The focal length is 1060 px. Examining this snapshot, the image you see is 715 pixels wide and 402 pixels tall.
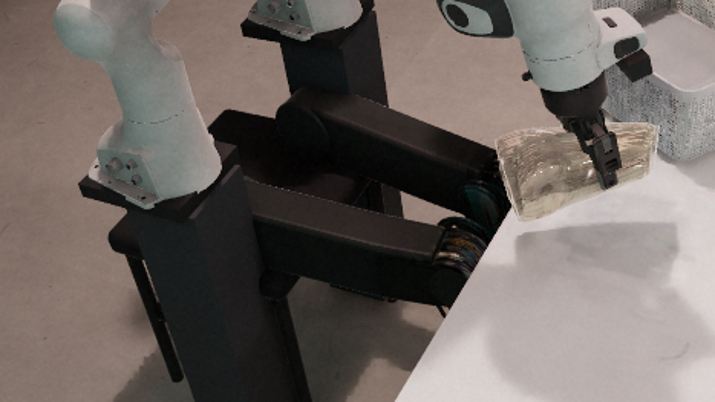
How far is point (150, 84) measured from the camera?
152.5 cm

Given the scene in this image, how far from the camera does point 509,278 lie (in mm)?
1362

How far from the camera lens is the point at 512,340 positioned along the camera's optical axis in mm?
1285

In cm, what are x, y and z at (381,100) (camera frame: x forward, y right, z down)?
(216.2, 5.0, -20.7)

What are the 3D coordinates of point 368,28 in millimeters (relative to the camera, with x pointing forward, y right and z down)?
(2036, 21, -335)

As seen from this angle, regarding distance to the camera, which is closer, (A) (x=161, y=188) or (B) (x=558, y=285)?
(B) (x=558, y=285)

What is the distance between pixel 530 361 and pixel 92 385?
1.346 m

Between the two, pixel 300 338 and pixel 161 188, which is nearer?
pixel 161 188

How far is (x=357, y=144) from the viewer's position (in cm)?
199.0

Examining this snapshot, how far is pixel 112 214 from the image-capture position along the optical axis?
2.768m

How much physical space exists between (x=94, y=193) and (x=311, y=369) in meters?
0.766

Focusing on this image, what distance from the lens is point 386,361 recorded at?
2272mm

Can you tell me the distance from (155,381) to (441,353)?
118.4cm

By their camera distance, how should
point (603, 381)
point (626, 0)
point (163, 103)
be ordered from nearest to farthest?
1. point (603, 381)
2. point (163, 103)
3. point (626, 0)

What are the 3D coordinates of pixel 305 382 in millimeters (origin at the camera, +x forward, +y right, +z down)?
(2065, -102, 355)

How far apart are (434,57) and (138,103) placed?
170.2 cm

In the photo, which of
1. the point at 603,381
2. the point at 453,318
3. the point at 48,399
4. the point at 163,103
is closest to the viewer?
the point at 603,381

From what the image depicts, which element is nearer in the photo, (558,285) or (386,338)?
(558,285)

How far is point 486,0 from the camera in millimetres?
1122

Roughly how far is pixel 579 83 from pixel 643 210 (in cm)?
33.4

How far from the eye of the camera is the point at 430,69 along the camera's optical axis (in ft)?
10.123

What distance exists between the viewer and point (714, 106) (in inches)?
56.32

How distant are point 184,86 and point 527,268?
581 millimetres
